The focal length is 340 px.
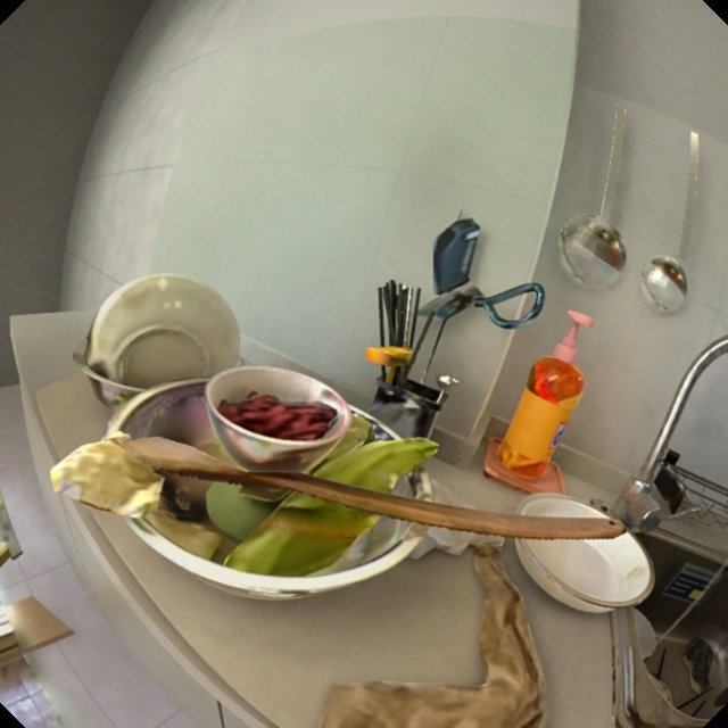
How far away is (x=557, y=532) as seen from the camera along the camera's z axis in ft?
0.618

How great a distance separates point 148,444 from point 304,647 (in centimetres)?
16.3

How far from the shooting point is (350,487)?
0.660 feet

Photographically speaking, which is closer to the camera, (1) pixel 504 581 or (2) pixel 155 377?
(1) pixel 504 581

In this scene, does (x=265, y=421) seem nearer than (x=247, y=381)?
Yes

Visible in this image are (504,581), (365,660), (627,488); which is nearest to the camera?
(365,660)

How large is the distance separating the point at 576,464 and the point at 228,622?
0.602 m

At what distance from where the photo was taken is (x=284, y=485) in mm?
192

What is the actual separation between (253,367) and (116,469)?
0.148 m

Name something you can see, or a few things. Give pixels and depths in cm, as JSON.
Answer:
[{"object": "orange-yellow utensil", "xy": [391, 356], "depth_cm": 36.8}, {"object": "chrome tap", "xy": [634, 510], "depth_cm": 36.0}, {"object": "wooden utensil", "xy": [165, 451], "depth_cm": 18.1}, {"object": "small white bowl", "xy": [245, 422], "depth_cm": 22.8}, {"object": "orange soap bottle", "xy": [539, 425], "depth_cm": 44.7}]

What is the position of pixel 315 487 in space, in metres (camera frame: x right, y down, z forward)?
(-0.029, 0.073, 0.193)

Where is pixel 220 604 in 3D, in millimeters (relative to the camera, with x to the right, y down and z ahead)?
(-96, 160, 175)

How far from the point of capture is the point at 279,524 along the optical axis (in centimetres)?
20.7

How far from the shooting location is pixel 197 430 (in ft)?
1.000

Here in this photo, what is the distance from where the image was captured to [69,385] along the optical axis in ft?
1.096

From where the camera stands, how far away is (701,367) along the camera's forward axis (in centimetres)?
31.8

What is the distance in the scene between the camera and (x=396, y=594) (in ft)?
0.744

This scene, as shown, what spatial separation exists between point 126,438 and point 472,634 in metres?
0.288
